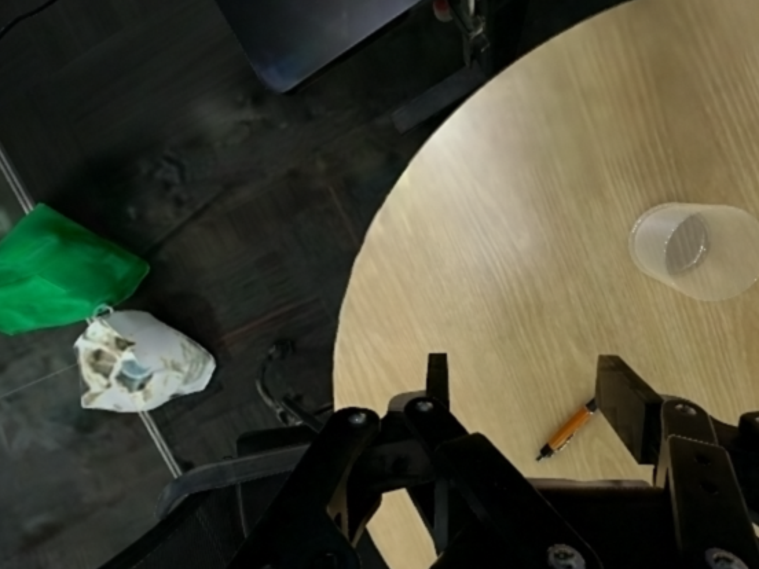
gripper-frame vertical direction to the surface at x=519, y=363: down
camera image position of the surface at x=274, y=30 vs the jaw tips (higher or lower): higher
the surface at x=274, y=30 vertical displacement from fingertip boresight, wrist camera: 8 inches up
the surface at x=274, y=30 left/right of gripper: left
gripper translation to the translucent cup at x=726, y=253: 9 inches to the right; 0 inches up; 9 inches forward
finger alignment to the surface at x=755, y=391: 12 inches to the right; 6 inches down
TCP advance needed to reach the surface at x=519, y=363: 11 inches
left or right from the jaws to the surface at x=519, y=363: right
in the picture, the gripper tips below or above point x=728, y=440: above
